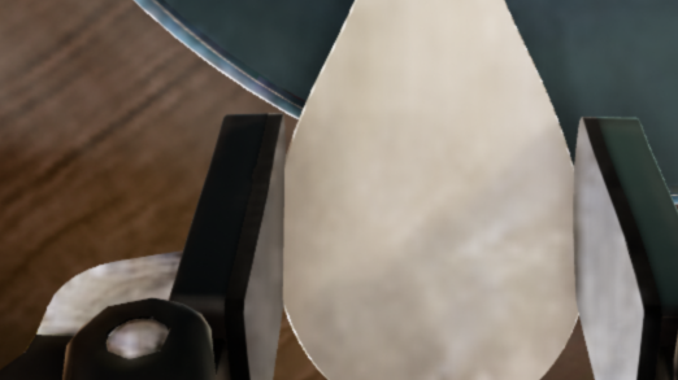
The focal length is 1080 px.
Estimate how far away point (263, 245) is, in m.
0.108
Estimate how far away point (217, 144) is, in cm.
12.0
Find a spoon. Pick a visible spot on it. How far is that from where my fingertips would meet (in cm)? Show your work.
Where the fingertips would meet: pixel (430, 183), depth ≈ 13.3 cm
Spoon: pixel (470, 269), depth ≈ 13.4 cm
Forward = object depth - fingertip depth = 13.4 - 13.3 = 0.1 cm
Right of the fingertips ≈ 0.5 cm
Down from the fingertips ≈ 1.1 cm
Distance = sqrt(forward^2 + right^2 + down^2) = sqrt(0.1^2 + 0.5^2 + 1.1^2) = 1.2 cm
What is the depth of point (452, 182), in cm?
13.5
